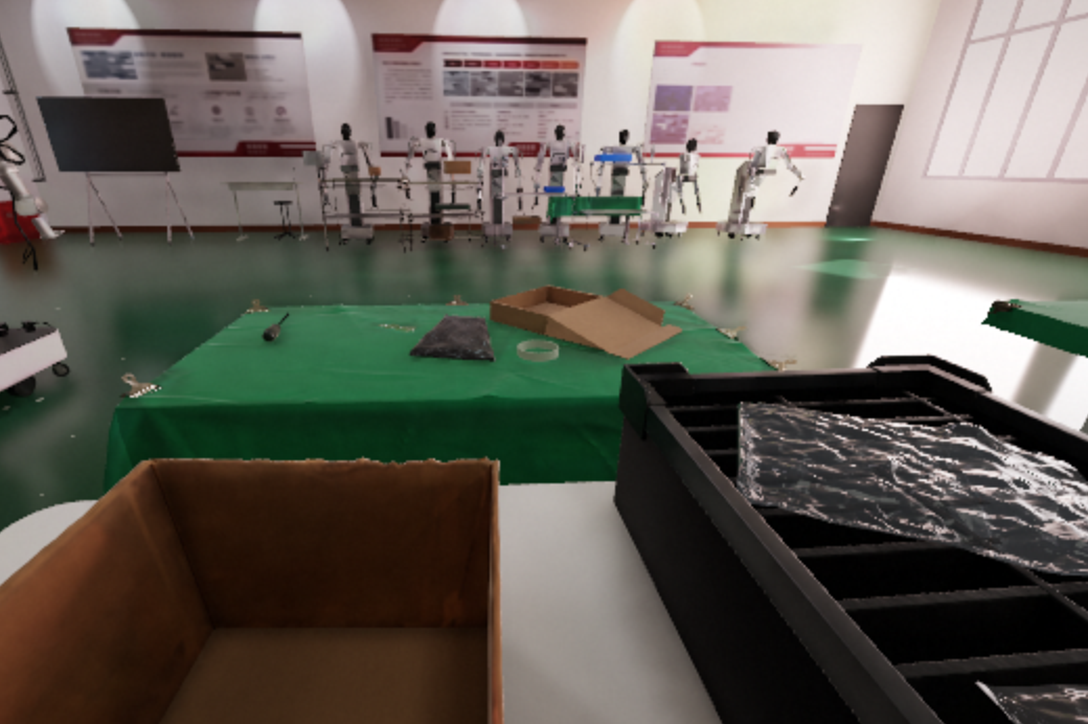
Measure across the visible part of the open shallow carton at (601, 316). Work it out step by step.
True span ~ 40.7 cm
Endpoints: (517, 293), (669, 336)
Span in pixels = sqrt((669 - 517)**2 + (336 - 293)**2) = 158 px
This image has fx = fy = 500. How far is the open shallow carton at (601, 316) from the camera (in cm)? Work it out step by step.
Depth = focal length * true span / span in pixels = 500 * 40.7 / 158 = 128.8 cm
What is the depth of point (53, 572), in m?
0.257
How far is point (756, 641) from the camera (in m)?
0.293
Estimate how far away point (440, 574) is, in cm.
37.0
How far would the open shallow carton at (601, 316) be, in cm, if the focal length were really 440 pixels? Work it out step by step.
Depth = focal length * true span / span in pixels = 440 * 40.7 / 158 = 113.3 cm
